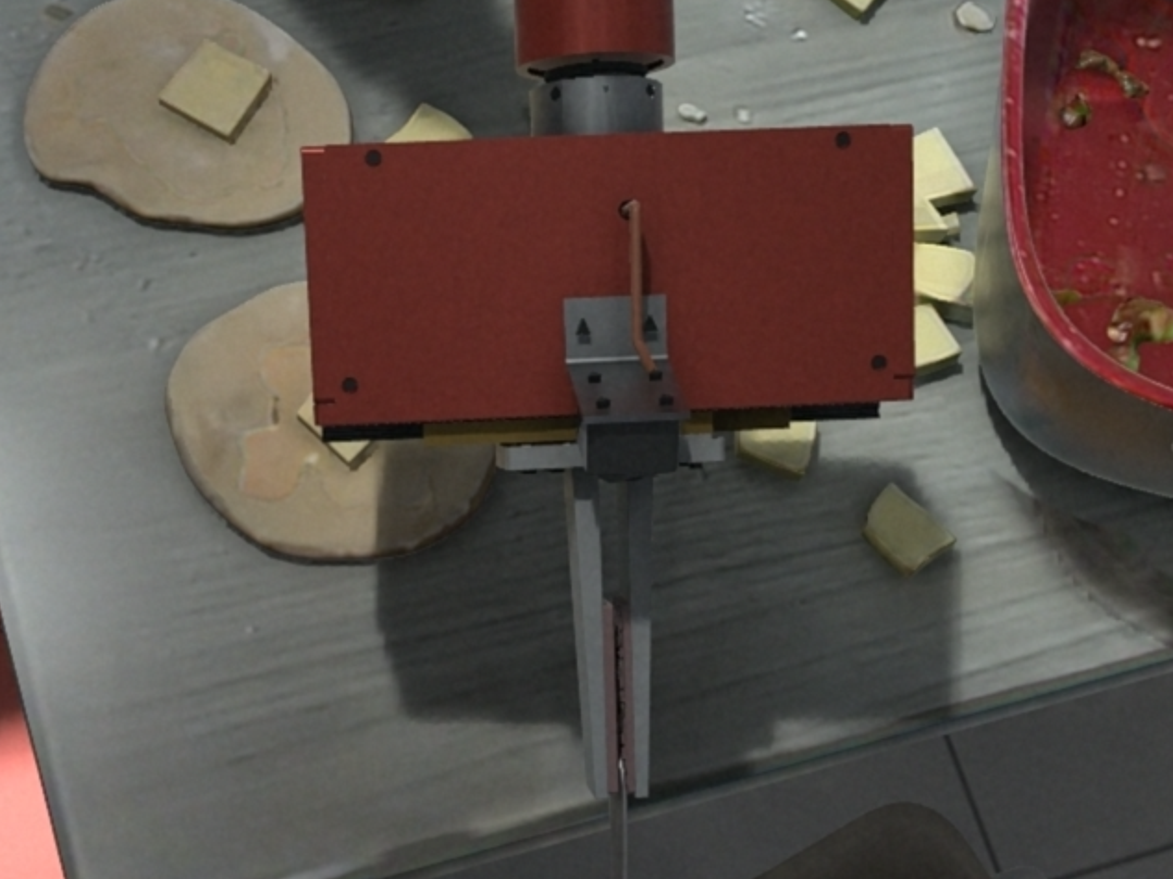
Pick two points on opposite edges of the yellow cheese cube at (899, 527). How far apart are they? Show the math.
Real span ≈ 2.8 cm
Edge pixels: (873, 501), (932, 560)
Apparent span = sqrt((932 - 873)^2 + (560 - 501)^2) = 83 px
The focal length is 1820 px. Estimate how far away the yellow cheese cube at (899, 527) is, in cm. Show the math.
Distance from the camera = focal length * real span / apparent span = 1820 * 2.8 / 83 = 61.4 cm
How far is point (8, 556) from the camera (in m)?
0.58
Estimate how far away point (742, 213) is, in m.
0.48
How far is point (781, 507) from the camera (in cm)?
61.9
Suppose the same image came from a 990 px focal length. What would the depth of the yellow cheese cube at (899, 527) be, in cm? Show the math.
Distance from the camera = focal length * real span / apparent span = 990 * 2.8 / 83 = 33.4 cm
